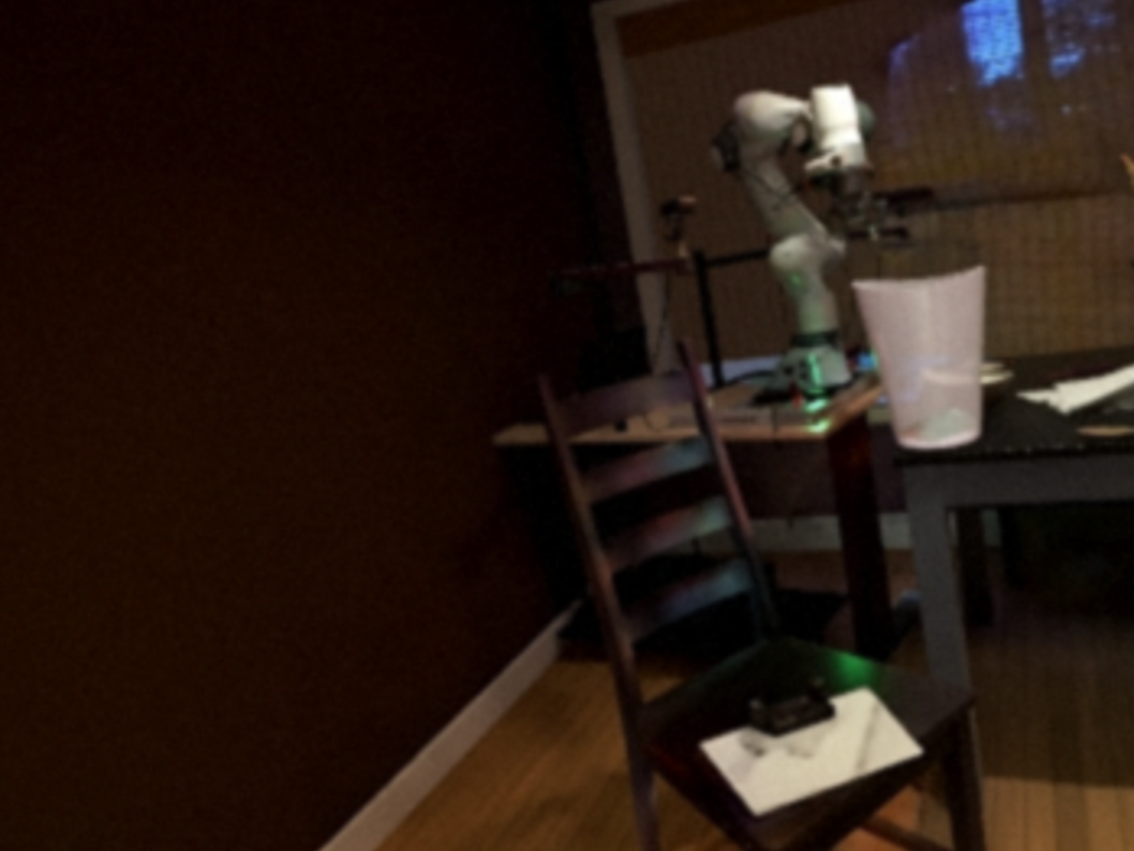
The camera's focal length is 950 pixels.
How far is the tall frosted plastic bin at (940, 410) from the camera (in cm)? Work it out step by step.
Actual span ≈ 19.8 cm
Edge pixels: (877, 368), (984, 354)
Apparent span = √((984 - 877)² + (368 - 354)²) = 108 px
Depth = focal length · actual span / apparent span = 950 · 19.8 / 108 = 174.2 cm
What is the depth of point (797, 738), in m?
1.477
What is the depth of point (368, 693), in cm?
218.9
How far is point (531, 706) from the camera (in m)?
2.698
